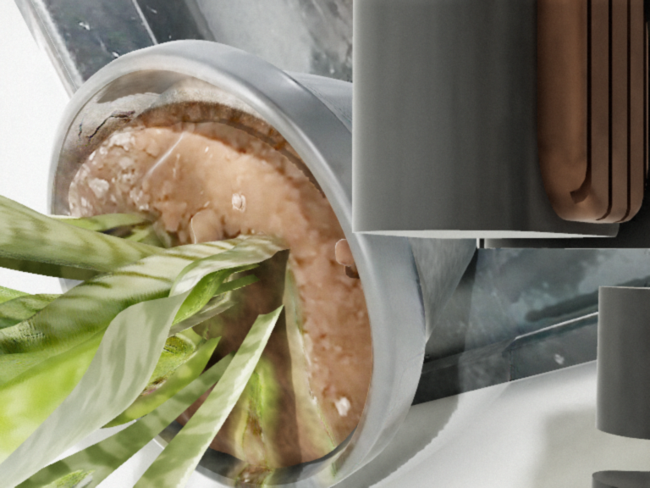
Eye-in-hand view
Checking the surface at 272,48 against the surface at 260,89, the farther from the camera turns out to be the surface at 272,48.
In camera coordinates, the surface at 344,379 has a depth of 37 cm.
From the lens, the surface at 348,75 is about 52 cm away.
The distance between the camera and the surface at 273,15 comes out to 55 cm.
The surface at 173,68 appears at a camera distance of 36 cm.
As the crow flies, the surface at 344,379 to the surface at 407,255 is 7 cm.
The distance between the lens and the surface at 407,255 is 33 cm.
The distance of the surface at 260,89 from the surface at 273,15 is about 23 cm.
